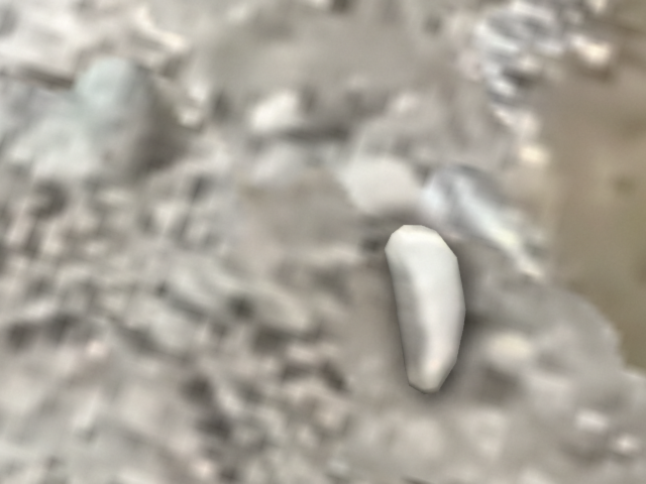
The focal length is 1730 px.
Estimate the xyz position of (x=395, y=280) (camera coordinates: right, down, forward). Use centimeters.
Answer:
(1.7, 0.9, 40.4)

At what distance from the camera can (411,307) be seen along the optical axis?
1.308 feet

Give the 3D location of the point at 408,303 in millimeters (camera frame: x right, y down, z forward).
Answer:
(20, 14, 399)

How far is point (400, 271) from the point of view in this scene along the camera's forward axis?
40.2cm

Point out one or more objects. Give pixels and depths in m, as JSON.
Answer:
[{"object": "pebble", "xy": [428, 272], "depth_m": 0.400}]

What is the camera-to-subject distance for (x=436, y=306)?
0.398 meters

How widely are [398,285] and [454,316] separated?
0.015 meters

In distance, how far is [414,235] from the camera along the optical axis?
15.94 inches

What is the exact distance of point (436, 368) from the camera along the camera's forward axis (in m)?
0.396

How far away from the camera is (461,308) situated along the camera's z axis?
1.316 feet

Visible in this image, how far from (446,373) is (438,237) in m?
0.032

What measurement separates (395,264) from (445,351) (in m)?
0.024

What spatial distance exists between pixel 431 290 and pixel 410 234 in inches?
0.60

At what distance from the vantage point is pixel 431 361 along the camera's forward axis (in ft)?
1.299

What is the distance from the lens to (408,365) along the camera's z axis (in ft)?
1.306
